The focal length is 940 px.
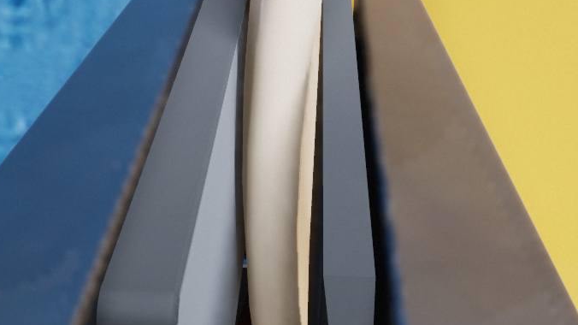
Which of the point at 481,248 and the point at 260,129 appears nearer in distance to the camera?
the point at 481,248

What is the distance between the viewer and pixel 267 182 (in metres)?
0.06

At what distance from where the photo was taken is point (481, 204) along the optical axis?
1.59 inches

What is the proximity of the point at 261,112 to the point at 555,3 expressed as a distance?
57mm

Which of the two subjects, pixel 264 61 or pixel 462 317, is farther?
pixel 264 61

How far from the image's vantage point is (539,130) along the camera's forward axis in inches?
4.42

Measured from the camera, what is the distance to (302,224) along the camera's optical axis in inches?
3.43

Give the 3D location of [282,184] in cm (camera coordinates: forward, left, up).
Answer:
(6.0, 0.0, -0.1)

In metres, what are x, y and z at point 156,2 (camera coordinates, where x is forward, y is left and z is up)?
(0.063, 0.009, 0.011)

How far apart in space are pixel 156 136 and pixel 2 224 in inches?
0.43

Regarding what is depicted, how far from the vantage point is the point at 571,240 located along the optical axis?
0.12m

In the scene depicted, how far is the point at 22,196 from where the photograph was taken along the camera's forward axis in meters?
0.04

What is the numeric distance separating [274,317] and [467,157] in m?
0.03

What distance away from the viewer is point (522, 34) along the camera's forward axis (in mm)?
104

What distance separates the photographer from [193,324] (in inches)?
1.61

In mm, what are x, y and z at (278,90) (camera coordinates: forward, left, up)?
(57, 1, 4)

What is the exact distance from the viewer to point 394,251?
0.04 m

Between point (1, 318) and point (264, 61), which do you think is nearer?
point (1, 318)
